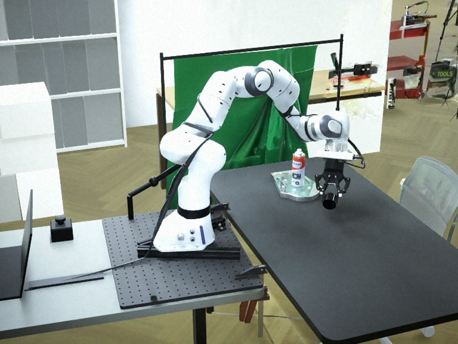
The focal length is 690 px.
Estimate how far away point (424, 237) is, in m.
2.594
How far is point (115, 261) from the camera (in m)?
2.416
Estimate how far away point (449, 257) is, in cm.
246.2
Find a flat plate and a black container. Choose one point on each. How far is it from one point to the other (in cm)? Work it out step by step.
Flat plate: pixel (280, 183), depth ≈ 299.1 cm
Black container: pixel (331, 196), depth ≈ 265.3 cm
Gap across the image ≈ 17.7 cm
Depth gap = 299.1 − 265.3 = 33.8 cm
Distance = √(gap across the image² + depth gap²) = √(17.7² + 33.8²) = 38.2 cm
